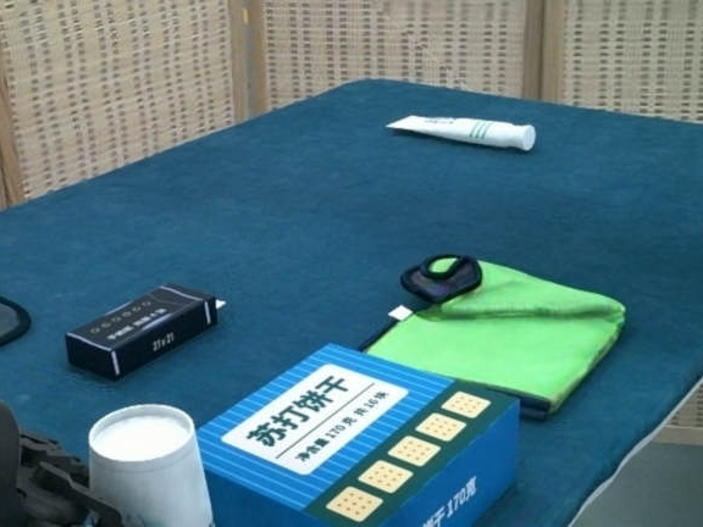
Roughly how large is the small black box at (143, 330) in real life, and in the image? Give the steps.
Real size: about 12.3 cm
Edges: (74, 365), (213, 296)
Size in pixels = sqrt((213 - 74)^2 + (365 - 296)^2) = 155 px
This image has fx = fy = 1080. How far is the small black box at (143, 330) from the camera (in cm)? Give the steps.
Distance = focal length * real size / size in pixels = 1080 * 12.3 / 155 = 85.7 cm
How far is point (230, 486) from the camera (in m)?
0.572
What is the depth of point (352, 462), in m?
0.580
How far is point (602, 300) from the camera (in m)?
0.826
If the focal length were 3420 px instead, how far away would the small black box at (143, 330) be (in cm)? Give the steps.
Distance = focal length * real size / size in pixels = 3420 * 12.3 / 155 = 271.4 cm
